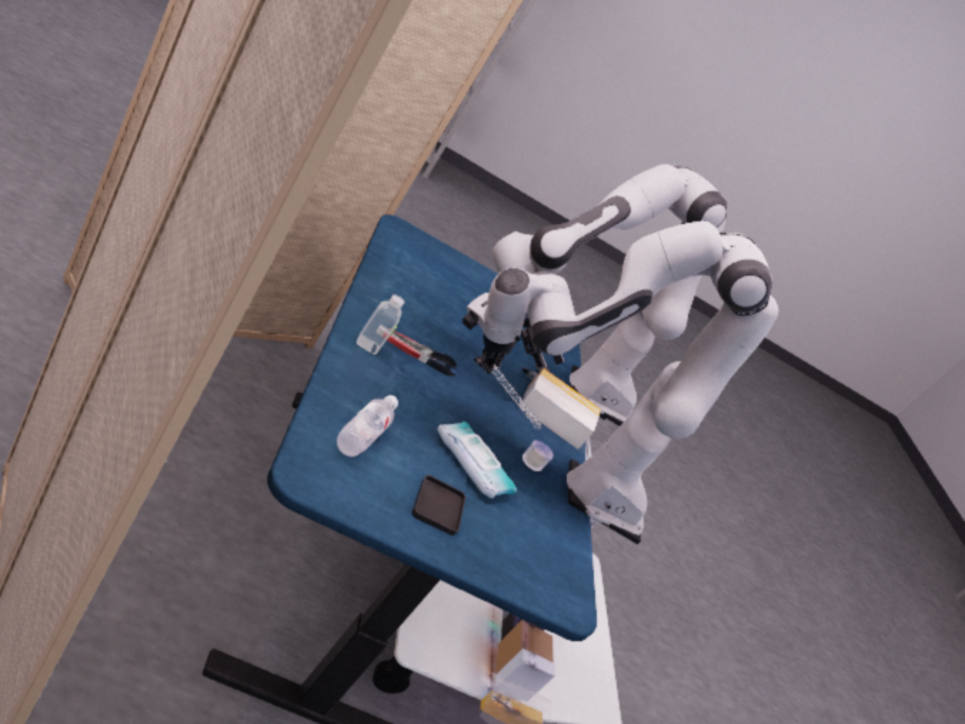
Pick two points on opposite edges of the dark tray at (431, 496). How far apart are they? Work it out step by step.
Real size ~ 10.8 cm
Edges: (416, 494), (462, 515)
Size in pixels = sqrt((462 - 416)**2 + (515 - 494)**2) = 51 px
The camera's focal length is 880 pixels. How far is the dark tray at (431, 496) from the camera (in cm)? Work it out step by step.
Depth = focal length * real size / size in pixels = 880 * 10.8 / 51 = 186.4 cm
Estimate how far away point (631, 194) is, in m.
2.10
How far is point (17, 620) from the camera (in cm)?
151.8
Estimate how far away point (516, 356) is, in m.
2.52
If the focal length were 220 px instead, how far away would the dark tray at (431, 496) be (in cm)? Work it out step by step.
Depth = focal length * real size / size in pixels = 220 * 10.8 / 51 = 46.6 cm
